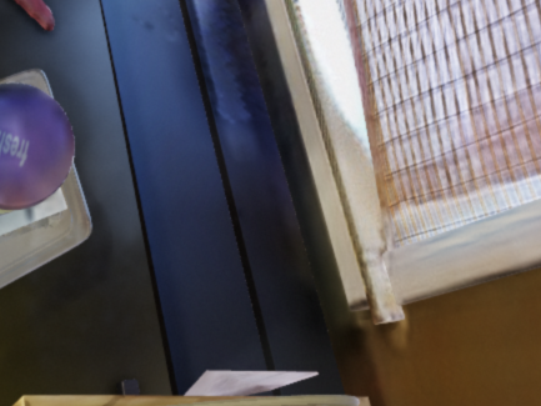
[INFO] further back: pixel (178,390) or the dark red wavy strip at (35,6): Pixel (178,390).
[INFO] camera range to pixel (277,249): 125.7 centimetres.
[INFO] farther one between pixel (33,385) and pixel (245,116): Pixel (245,116).
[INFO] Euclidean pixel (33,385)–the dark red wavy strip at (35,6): 35.8 centimetres.
